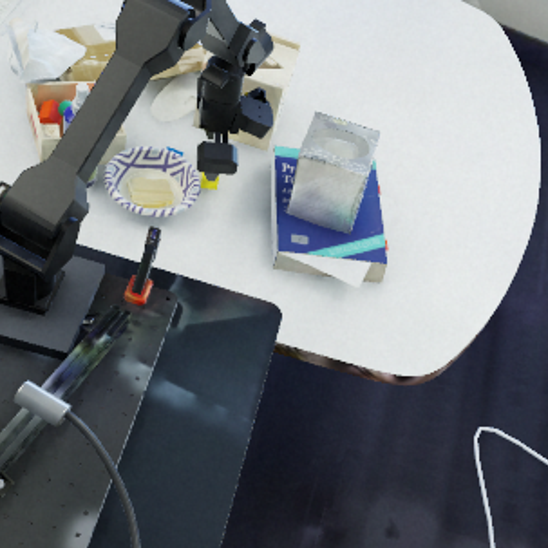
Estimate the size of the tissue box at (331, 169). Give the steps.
Actual size ≈ 17.0 cm
Endpoints: (316, 224), (346, 121)
Apparent size = √((346 − 316)² + (224 − 121)²) = 107 px
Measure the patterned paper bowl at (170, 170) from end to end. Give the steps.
Actual size ≈ 15.0 cm
Endpoints: (104, 181), (200, 181)
Apparent size = 200 − 104 = 96 px
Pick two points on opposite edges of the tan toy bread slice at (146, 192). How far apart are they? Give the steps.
Actual size ≈ 7.0 cm
Endpoints: (128, 192), (173, 192)
Apparent size = 173 − 128 = 45 px
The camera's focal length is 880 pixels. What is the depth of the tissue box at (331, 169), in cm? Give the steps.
Depth = focal length × actual size / apparent size = 880 × 17.0 / 107 = 139.8 cm
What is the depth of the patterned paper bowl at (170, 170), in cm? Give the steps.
Depth = focal length × actual size / apparent size = 880 × 15.0 / 96 = 137.5 cm
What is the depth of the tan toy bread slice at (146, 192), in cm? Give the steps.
Depth = focal length × actual size / apparent size = 880 × 7.0 / 45 = 136.9 cm
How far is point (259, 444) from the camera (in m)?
2.07
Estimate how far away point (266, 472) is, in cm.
203.1
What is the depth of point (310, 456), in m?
2.09
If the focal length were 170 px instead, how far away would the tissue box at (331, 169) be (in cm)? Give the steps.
Depth = focal length × actual size / apparent size = 170 × 17.0 / 107 = 27.0 cm
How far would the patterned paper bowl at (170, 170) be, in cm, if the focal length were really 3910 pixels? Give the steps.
Depth = focal length × actual size / apparent size = 3910 × 15.0 / 96 = 610.9 cm
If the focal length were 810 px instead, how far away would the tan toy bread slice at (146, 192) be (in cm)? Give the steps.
Depth = focal length × actual size / apparent size = 810 × 7.0 / 45 = 126.0 cm
